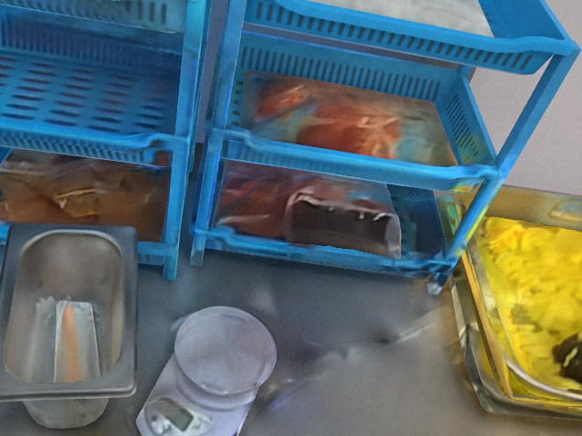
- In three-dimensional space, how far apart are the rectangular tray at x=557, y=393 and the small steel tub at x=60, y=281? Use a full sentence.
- Going straight from the rectangular tray at x=557, y=393 to the small steel tub at x=60, y=281 covers 47.6 centimeters.
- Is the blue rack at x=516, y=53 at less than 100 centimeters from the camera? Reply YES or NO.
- YES
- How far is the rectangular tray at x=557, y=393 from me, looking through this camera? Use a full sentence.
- The camera sees the rectangular tray at x=557, y=393 at a depth of 57.8 centimeters.
